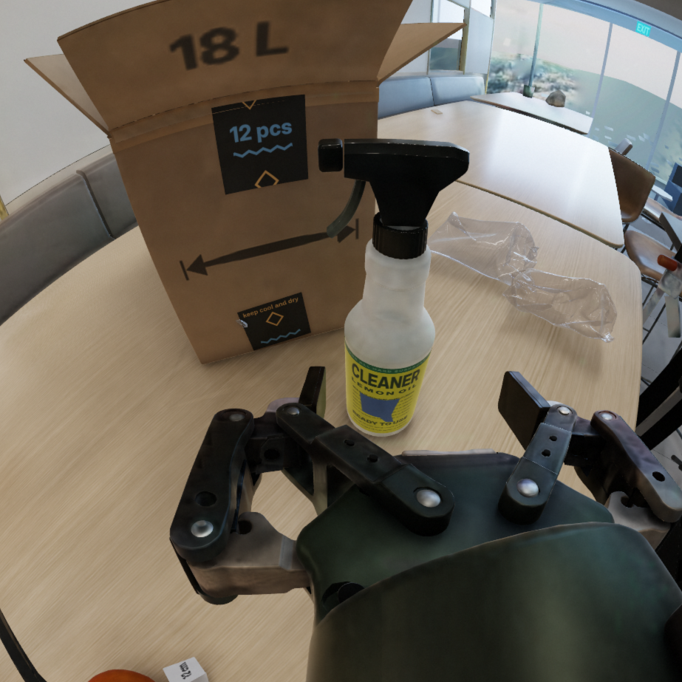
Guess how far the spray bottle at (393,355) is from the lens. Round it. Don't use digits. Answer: nine inches
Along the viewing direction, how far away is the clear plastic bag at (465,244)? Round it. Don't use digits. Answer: seventeen inches
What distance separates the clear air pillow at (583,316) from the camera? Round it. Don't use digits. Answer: thirteen inches
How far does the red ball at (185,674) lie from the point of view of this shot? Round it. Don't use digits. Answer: six inches
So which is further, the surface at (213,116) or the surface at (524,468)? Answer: the surface at (213,116)
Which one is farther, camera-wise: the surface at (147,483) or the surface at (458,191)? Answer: the surface at (458,191)
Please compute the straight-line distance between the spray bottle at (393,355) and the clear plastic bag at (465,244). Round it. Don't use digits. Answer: eleven inches
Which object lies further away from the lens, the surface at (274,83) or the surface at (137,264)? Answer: the surface at (137,264)
